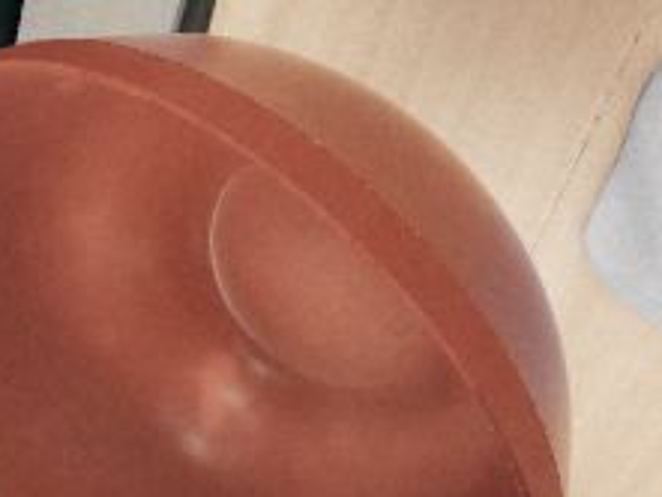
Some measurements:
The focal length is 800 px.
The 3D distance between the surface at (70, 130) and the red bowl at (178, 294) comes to 0.057 m.
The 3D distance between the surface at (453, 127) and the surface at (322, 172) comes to 0.193 m.
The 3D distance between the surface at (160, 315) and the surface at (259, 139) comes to 0.122 m.
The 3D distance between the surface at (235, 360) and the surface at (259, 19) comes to 0.139 m.
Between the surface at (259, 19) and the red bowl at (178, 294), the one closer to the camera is the red bowl at (178, 294).
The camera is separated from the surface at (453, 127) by 0.274 m.
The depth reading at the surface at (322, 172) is 0.089 m.
